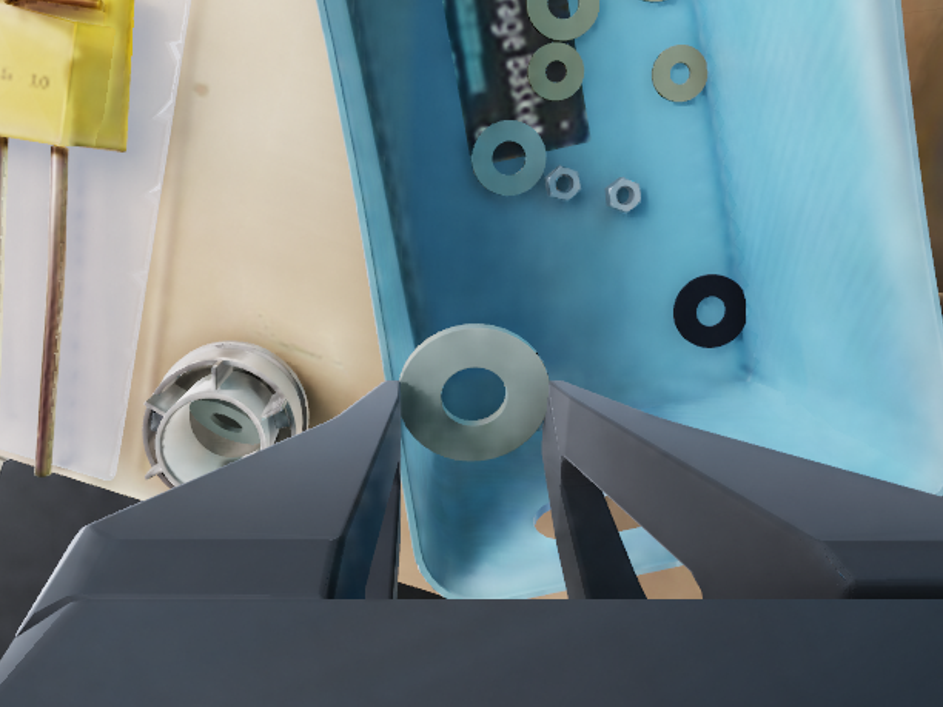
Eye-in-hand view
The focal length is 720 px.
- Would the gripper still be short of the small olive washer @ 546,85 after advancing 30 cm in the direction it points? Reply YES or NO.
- NO.
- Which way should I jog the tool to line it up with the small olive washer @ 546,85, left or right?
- Right.
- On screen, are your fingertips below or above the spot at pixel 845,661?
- Above.
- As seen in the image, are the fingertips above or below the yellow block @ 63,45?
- Below.
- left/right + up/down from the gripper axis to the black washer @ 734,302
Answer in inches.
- 3.8 in right / 1.0 in down.
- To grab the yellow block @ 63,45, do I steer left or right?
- Left.
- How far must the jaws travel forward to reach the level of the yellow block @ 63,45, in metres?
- Approx. 0.108 m.
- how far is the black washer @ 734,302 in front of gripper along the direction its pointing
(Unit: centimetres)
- Approx. 10.9 cm.
